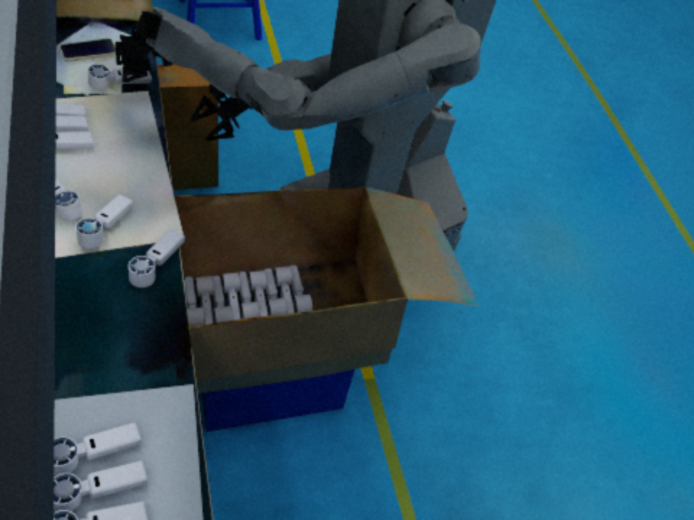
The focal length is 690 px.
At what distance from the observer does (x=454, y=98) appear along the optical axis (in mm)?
3285

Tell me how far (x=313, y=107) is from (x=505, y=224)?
1.434 m

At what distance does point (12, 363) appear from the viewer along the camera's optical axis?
667 millimetres

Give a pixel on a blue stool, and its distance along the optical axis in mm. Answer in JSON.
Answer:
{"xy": [255, 5], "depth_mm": 3208}

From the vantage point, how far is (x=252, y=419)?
2.107 meters

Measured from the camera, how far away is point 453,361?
2374 mm

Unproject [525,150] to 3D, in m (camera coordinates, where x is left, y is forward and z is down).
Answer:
(-0.817, 3.123, -0.499)

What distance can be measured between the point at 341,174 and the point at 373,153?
215 millimetres

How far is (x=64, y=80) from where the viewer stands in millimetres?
1934

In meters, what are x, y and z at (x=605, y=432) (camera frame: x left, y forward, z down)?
(-0.866, 2.285, 0.579)

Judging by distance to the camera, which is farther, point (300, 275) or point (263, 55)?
point (263, 55)

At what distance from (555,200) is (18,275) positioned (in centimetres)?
256.3

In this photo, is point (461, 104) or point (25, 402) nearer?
point (25, 402)

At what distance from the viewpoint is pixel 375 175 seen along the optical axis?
2.079m

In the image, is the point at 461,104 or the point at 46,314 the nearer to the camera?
the point at 46,314

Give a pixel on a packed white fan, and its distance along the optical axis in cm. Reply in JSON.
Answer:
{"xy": [286, 276], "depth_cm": 206.6}

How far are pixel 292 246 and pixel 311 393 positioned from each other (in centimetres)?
44.6

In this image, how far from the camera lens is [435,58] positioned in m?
1.582

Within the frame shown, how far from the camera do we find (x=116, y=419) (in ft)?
4.451
